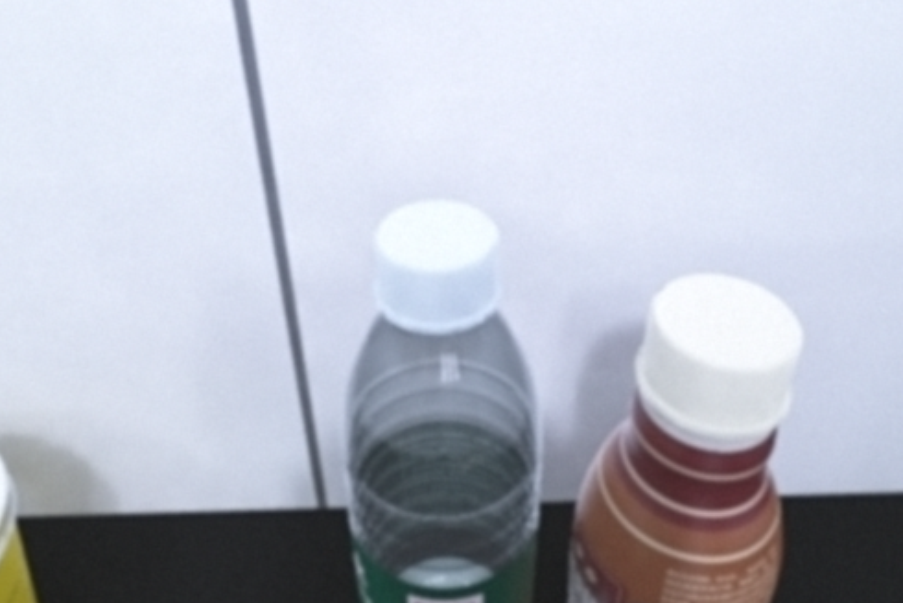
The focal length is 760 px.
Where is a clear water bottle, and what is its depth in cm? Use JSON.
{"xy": [459, 495], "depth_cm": 19.0}
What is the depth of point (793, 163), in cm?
24.5
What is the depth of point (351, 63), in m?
0.22
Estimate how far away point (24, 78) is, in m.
0.23
